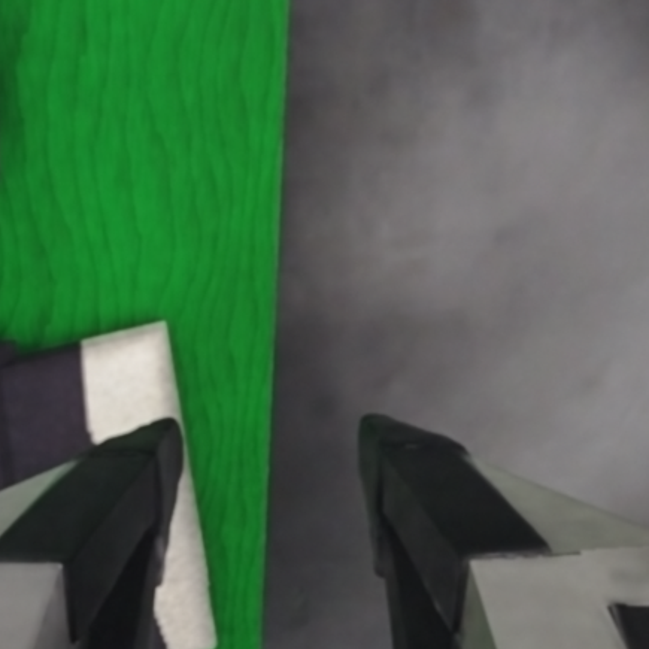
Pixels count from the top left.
Query: At what distance from the camera does the spot at (x=406, y=430) appear? [cm] No need to be exact. Spell it out.
Result: Fifteen centimetres
Query: Can you tell how far the spot at (x=294, y=196) is from the camera? [cm] No need to be exact. Spell it out.
Result: Twenty-nine centimetres
Query: Could you estimate how far the spot at (x=466, y=390) is from the camera? [cm] No need to be exact. Spell it out.
Result: Thirty-six centimetres
Query: Need depth of the spot at (x=640, y=434) from the camera. [cm] No need to be exact. Spell it out.
Result: Forty-one centimetres
Query: Let me know the depth of the spot at (x=616, y=208). [cm] No need to be exact. Spell it out.
Result: Thirty-four centimetres
Query: Find the depth of the spot at (x=324, y=288). [cm] No need to be exact. Spell it out.
Result: Thirty-one centimetres
Query: distance from the spot at (x=466, y=390) to the spot at (x=294, y=196)? [cm] No need to be exact. Spell it out.
Result: Eleven centimetres
Query: How far back from the lens is the spot at (x=467, y=109)? [cm] No need to be exact. Spell it out.
Result: Thirty centimetres
